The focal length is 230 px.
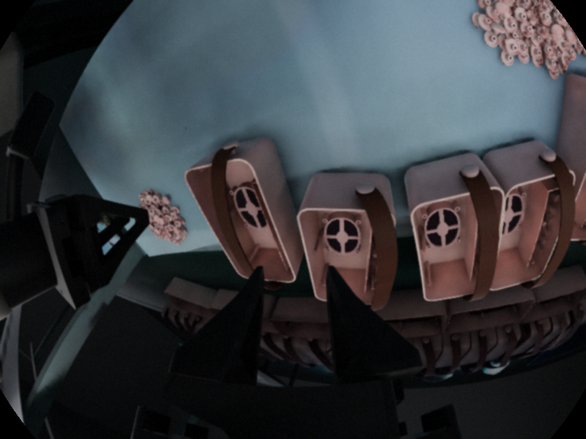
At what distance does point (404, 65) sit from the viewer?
0.501 ft

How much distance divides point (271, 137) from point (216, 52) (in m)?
0.112

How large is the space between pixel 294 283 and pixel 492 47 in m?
0.461

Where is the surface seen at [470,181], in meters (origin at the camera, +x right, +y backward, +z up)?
(0.137, -0.142, 0.029)

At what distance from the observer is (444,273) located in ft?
0.872

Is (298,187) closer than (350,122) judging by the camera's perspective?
No

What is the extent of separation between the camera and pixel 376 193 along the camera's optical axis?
0.592 ft

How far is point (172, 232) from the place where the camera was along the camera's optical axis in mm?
396

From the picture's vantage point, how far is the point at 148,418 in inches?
1.68

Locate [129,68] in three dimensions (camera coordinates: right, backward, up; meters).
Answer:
(-0.220, -0.212, 0.204)

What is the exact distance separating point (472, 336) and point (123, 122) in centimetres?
72.1

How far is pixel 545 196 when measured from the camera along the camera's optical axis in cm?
12.9

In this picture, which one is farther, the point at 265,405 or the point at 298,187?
the point at 298,187

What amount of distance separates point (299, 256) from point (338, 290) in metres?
0.190

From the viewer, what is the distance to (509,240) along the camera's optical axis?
218 millimetres

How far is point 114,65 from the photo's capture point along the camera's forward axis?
0.694 ft

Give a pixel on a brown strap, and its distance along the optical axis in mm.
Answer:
(231,235), 211 mm

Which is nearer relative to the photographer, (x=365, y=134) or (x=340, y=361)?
(x=340, y=361)
